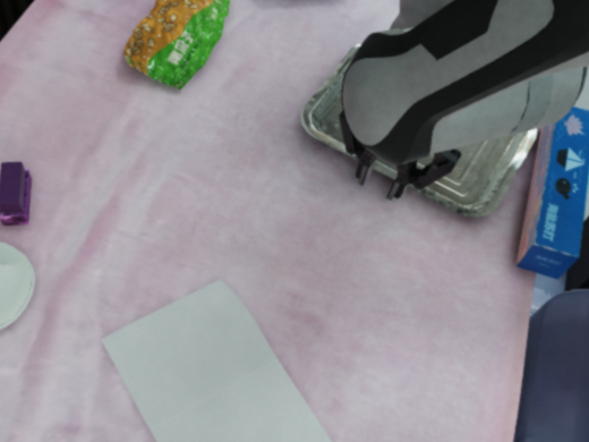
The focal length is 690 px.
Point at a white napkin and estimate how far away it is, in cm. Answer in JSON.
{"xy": [203, 418], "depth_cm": 68.0}
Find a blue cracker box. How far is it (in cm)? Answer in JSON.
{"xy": [563, 153], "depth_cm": 79.3}
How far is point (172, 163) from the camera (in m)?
0.83
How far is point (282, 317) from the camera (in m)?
0.74
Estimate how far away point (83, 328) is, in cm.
72.7
